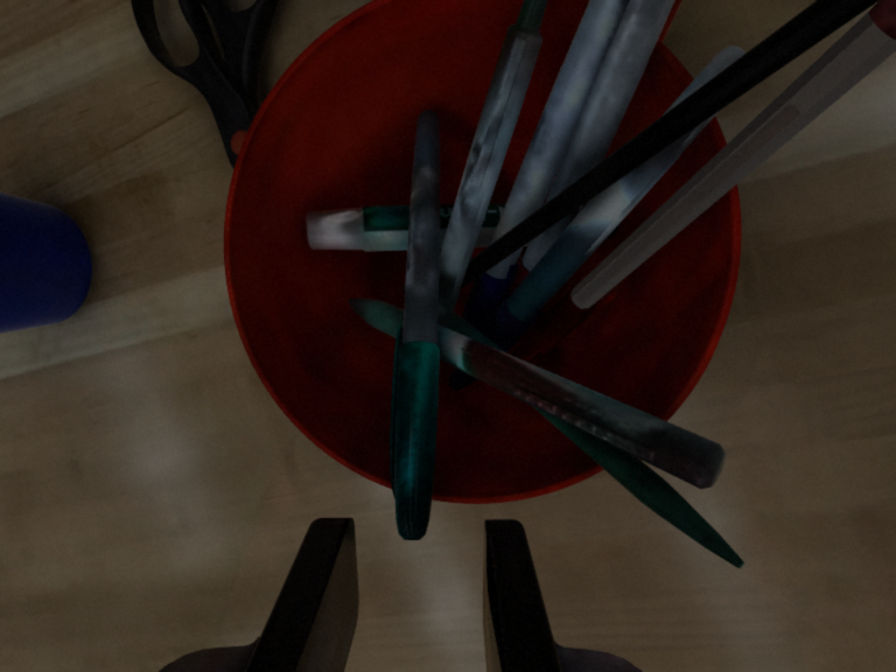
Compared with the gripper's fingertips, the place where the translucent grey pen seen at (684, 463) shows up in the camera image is higher.
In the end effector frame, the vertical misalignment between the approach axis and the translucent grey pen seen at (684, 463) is 0.013 m up.
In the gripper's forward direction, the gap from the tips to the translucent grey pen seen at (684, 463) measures 0.014 m.
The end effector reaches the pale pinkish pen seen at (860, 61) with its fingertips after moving 0.075 m right, 0.088 m up and 0.009 m forward.
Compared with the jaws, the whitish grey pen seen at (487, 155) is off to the right.
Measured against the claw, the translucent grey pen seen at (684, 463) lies right.
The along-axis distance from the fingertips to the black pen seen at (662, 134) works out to 0.033 m.
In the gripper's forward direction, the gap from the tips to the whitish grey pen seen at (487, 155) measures 0.059 m.
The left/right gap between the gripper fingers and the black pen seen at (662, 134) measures 0.053 m right.
